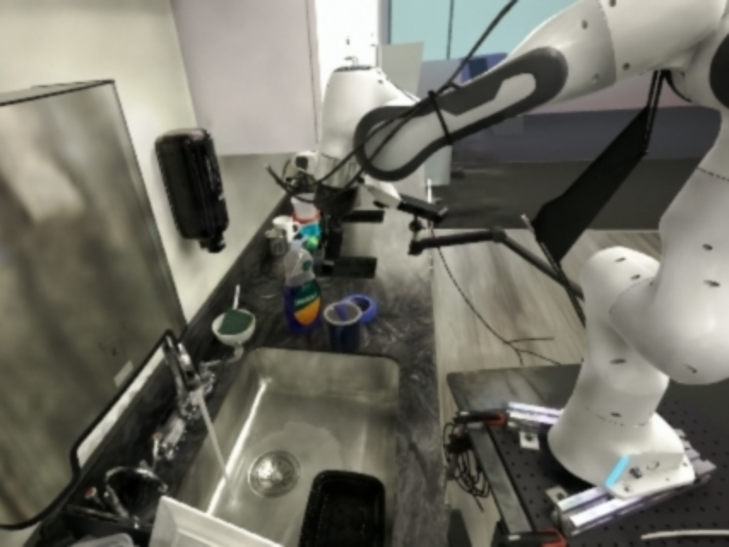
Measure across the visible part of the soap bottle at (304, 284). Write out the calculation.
Actual span: about 9.2 cm
Opposite edges: (284, 284), (317, 284)
Span in the image = 317 - 284 = 33 px
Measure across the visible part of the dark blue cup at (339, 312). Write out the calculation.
Actual span: about 9.4 cm
Opposite edges: (323, 312), (361, 312)
Span in the image = 361 - 323 = 38 px
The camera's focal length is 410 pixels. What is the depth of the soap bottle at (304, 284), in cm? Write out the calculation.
Depth = focal length * actual span / span in the image = 410 * 9.2 / 33 = 114.3 cm
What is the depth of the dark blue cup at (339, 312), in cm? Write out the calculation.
Depth = focal length * actual span / span in the image = 410 * 9.4 / 38 = 101.4 cm
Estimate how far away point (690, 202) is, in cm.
51.9
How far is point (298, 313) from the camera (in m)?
1.10
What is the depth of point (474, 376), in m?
1.05
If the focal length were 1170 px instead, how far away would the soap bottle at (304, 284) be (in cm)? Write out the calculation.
Depth = focal length * actual span / span in the image = 1170 * 9.2 / 33 = 326.2 cm
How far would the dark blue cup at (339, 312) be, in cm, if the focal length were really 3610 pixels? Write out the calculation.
Depth = focal length * actual span / span in the image = 3610 * 9.4 / 38 = 893.0 cm
